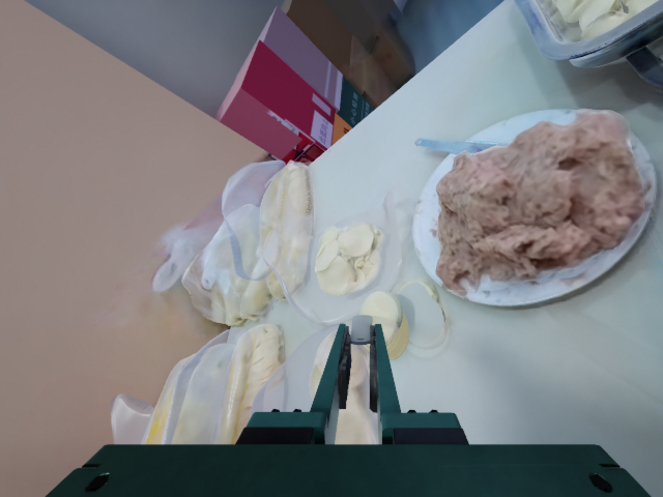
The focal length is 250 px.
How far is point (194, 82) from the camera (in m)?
1.163
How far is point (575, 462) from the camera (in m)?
0.069
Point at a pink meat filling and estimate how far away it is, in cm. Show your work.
Location: (508, 221)
Endpoints: (514, 138), (554, 272)
Apparent size = √((554 - 514)² + (272 - 138)²) = 140 px
Real size ≈ 12.7 cm
Depth = focal length · real size / apparent size = 250 · 12.7 / 140 = 22.7 cm
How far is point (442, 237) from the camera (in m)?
0.300
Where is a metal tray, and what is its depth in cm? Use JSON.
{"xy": [660, 72], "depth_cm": 19.7}
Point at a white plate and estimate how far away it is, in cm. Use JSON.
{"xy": [428, 194], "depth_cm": 35.9}
